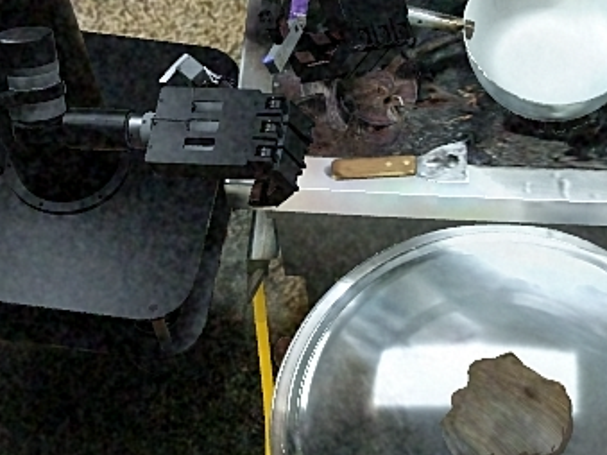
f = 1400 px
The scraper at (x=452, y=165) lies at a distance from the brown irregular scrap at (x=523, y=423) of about 0.40 m.
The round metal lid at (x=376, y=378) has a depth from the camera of 1.73 m.
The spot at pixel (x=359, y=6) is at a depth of 1.76 m.
